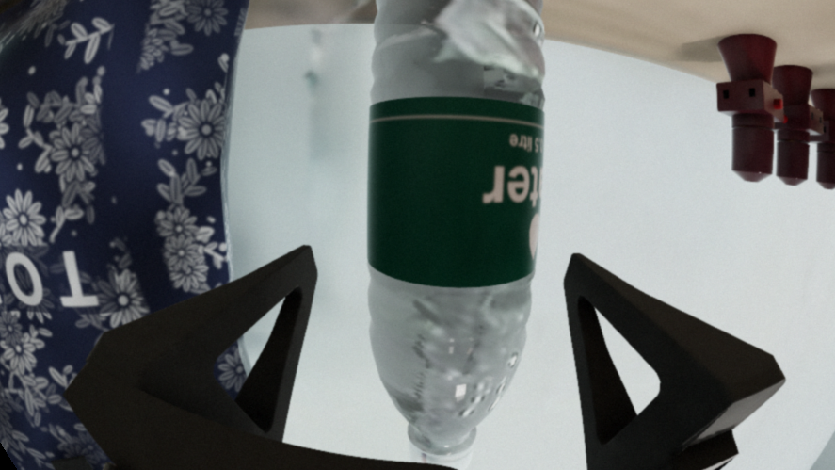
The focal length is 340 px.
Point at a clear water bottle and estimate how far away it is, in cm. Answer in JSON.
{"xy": [473, 56], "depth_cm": 8.8}
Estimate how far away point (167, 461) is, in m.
0.028
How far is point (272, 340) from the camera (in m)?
0.093
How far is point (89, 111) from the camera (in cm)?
7.5
